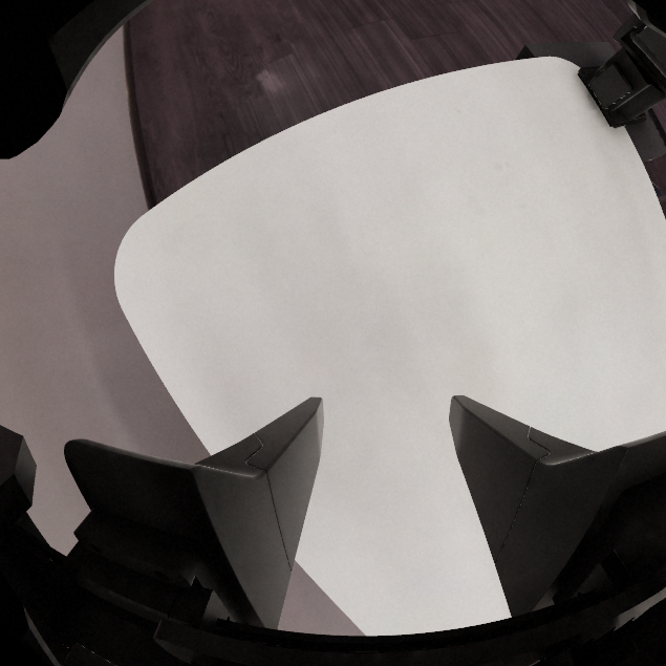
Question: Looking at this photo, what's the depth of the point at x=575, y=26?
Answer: The camera is 64cm from the point at x=575, y=26.

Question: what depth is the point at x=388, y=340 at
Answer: Maybe 20cm.

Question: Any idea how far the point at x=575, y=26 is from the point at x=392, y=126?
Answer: Roughly 159cm.

